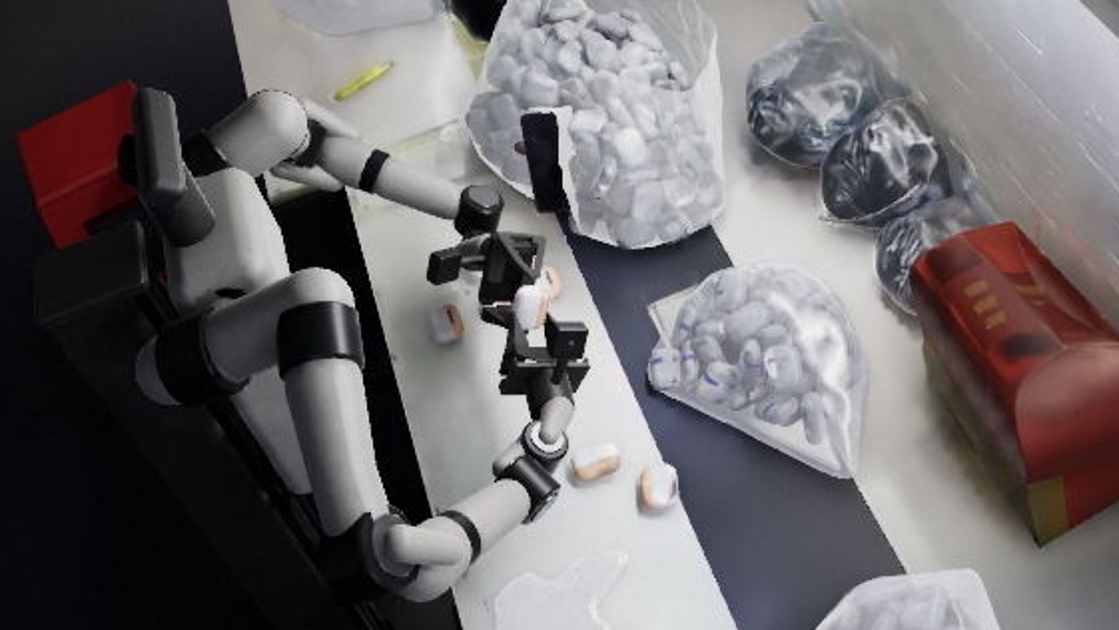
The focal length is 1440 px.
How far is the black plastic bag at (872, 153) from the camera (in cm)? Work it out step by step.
Real span ~ 18.4 cm
Edge pixels: (822, 199), (921, 110)
Span in the image = sqrt((921 - 822)**2 + (199 - 110)**2) = 133 px
Distance = focal length * real span / span in the image = 1440 * 18.4 / 133 = 199.2 cm
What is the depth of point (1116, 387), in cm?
151.0
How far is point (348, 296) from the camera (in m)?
1.497
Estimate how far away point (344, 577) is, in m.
1.387
